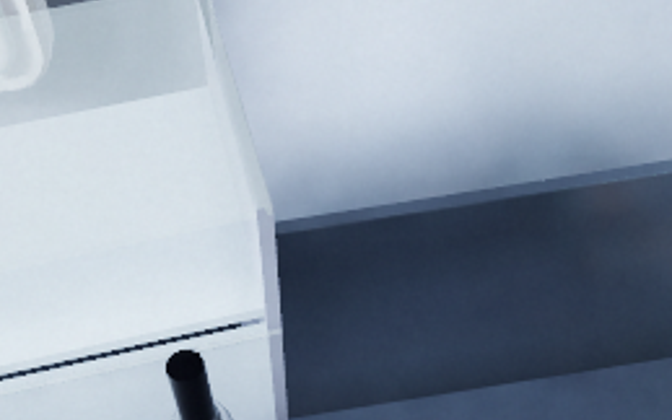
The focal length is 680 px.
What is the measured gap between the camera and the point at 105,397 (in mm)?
144

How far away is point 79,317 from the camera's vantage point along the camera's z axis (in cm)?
14.0

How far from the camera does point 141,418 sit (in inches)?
6.01

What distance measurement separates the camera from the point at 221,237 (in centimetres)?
15.9

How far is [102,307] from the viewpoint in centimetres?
14.3

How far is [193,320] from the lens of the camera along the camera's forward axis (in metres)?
0.141
